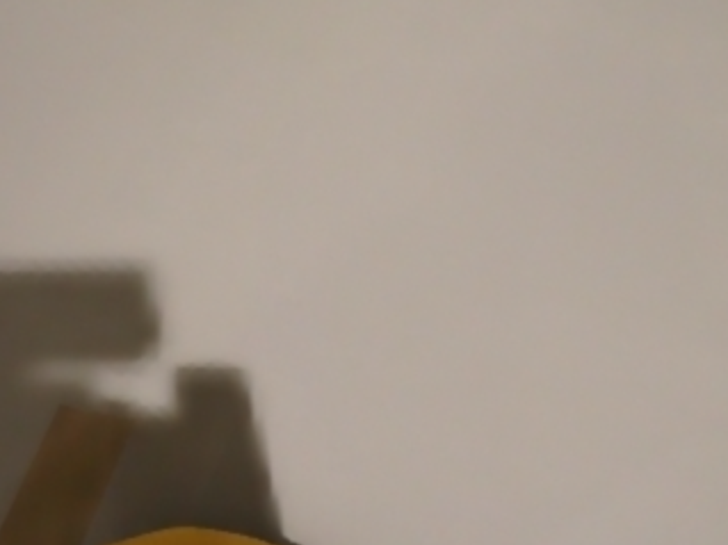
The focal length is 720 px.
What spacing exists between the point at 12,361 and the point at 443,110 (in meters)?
0.183

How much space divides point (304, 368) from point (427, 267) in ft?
0.187

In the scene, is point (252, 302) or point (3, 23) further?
point (3, 23)

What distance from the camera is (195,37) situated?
0.296m

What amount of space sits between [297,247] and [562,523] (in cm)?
12.2

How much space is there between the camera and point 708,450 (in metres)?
0.234

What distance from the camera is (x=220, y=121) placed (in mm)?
277

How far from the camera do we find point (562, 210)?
0.270 m

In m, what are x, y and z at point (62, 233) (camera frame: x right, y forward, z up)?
(-0.108, 0.250, 0.014)

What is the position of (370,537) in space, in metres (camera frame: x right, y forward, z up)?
(0.002, 0.214, -0.078)

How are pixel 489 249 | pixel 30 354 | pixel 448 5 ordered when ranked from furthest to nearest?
pixel 448 5
pixel 489 249
pixel 30 354

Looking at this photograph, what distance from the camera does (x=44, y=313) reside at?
0.236 metres

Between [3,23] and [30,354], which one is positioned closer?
[30,354]

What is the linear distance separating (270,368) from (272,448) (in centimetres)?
2.6

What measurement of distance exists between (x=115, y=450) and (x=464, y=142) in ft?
0.553

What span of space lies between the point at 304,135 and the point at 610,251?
0.120m

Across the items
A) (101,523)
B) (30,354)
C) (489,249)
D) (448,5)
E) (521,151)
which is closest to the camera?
(101,523)

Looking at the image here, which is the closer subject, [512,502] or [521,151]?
[512,502]

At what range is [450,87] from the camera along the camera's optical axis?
29.3 cm

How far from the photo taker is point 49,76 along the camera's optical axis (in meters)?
0.281

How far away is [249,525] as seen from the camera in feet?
0.696

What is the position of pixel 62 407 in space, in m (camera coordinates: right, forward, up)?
(-0.095, 0.223, -0.043)

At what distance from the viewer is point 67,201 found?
0.841 feet
